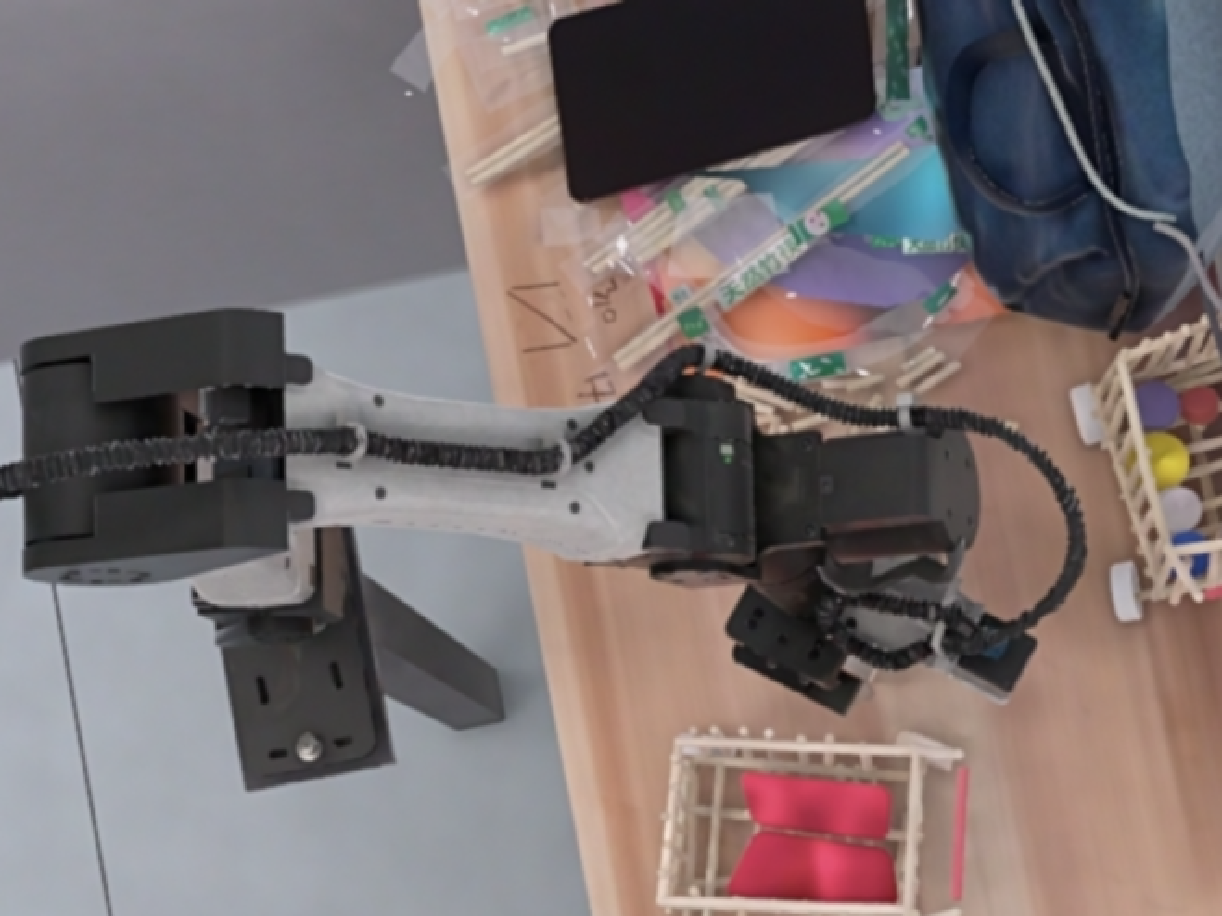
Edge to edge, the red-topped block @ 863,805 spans 0.03 m.
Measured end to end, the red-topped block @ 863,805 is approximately 0.07 m.
